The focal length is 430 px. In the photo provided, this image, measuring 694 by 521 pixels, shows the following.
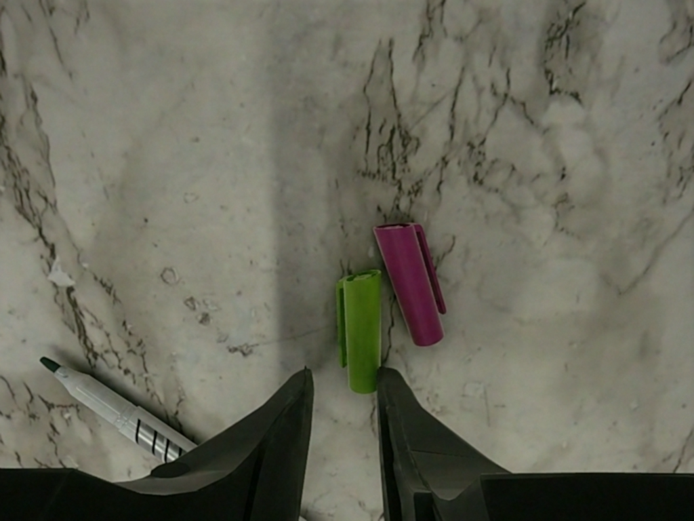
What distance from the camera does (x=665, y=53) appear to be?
123mm

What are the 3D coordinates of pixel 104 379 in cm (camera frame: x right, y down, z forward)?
(-9.0, 4.4, 15.9)

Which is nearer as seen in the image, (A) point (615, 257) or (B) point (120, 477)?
(A) point (615, 257)

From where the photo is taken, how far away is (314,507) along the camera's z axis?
17.4 cm

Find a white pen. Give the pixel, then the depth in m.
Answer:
(100,402), 0.151 m

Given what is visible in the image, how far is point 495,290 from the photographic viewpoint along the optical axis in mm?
145

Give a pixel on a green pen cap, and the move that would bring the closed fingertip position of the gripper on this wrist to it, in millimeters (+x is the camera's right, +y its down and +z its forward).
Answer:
(363, 285), offset (6, -26, -6)

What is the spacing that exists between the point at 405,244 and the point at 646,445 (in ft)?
0.410

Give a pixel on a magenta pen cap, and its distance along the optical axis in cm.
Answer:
(415, 264), 13.1 cm

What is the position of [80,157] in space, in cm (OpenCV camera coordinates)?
(-8.4, -3.2, 13.6)

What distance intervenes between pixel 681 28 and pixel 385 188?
0.093m

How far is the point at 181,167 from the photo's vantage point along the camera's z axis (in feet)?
0.445

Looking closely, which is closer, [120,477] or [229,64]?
[229,64]

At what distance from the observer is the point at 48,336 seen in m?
0.154

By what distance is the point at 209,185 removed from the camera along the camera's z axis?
0.137 metres

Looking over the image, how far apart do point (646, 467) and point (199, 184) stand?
0.194 m

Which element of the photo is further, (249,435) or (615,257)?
(615,257)

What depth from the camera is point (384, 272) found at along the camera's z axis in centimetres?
14.4

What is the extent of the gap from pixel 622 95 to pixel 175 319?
0.522ft

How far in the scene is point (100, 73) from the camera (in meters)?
0.128
